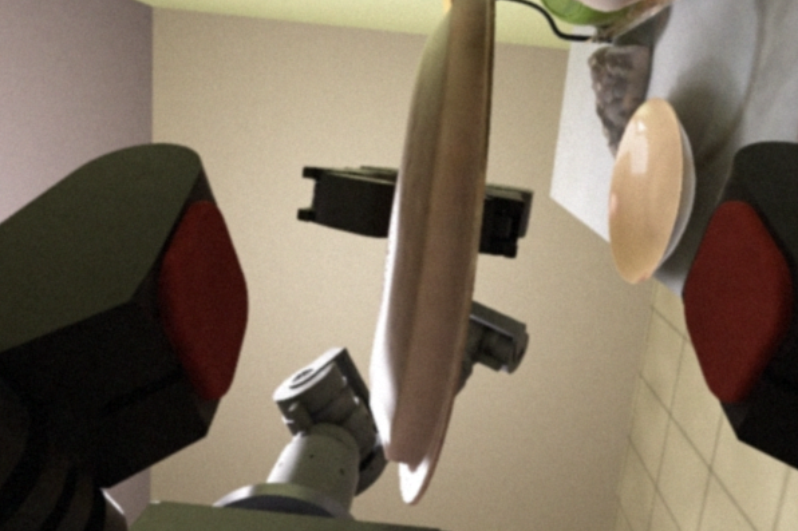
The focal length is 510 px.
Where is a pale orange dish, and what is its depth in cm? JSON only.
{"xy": [643, 221], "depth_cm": 74.4}
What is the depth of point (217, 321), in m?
0.10
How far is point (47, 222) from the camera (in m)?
0.09
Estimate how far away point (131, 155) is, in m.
0.10
